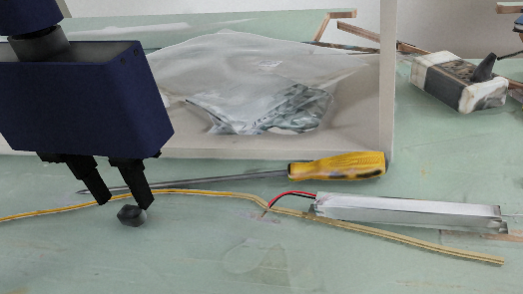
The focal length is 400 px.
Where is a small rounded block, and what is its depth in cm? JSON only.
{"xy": [129, 217], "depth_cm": 41.4}
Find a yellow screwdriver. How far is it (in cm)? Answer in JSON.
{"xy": [344, 166], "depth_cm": 43.2}
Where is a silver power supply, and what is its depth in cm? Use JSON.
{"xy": [385, 207], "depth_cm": 38.6}
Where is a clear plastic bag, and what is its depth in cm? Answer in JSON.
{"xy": [309, 105], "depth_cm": 52.8}
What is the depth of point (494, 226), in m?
0.367
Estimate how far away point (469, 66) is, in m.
0.559
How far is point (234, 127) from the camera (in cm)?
50.2
